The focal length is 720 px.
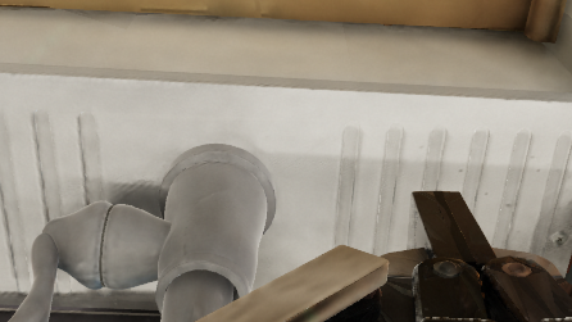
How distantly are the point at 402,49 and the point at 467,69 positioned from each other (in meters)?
0.038

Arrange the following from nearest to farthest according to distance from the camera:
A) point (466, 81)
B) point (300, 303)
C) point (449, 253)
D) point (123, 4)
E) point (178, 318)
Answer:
point (300, 303), point (449, 253), point (178, 318), point (466, 81), point (123, 4)

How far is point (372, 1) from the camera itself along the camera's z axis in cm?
38.0

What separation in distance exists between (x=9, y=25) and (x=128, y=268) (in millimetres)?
166

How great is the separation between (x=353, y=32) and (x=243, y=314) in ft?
0.986

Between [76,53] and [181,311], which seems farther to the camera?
[76,53]

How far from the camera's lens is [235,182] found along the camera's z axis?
0.289 m

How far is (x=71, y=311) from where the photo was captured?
1.125ft

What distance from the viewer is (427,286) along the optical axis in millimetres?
119

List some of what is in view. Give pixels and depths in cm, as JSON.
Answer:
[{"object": "faucet handle", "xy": [49, 248], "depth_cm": 26.0}, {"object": "grey faucet", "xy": [236, 205], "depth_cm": 27.8}]

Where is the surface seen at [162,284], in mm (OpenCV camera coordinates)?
(-43, 42, 248)

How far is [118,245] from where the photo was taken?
10.22 inches

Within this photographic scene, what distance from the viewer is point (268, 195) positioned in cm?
30.8

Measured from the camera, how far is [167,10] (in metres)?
0.382

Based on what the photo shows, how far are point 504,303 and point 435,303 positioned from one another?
0.039ft

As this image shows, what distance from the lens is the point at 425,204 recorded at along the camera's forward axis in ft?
0.519

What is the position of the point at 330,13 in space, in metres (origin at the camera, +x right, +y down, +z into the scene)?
(0.024, -0.078, 0.384)

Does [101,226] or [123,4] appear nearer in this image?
[101,226]
